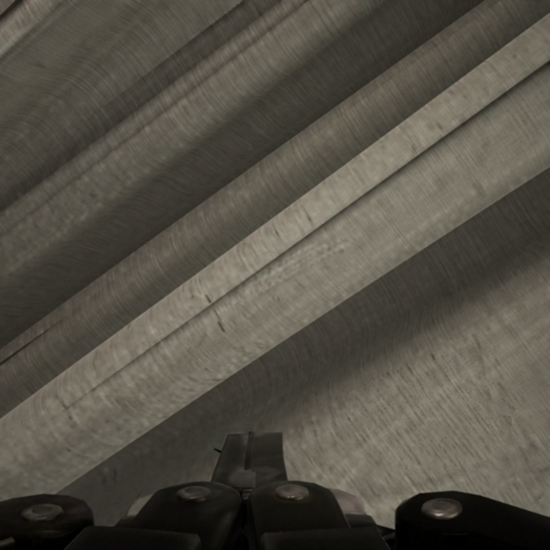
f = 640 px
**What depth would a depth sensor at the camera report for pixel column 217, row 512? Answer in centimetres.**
7.8 centimeters or so.

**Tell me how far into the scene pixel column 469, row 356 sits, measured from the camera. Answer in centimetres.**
Its depth is about 38.4 centimeters.

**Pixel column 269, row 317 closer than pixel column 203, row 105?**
Yes

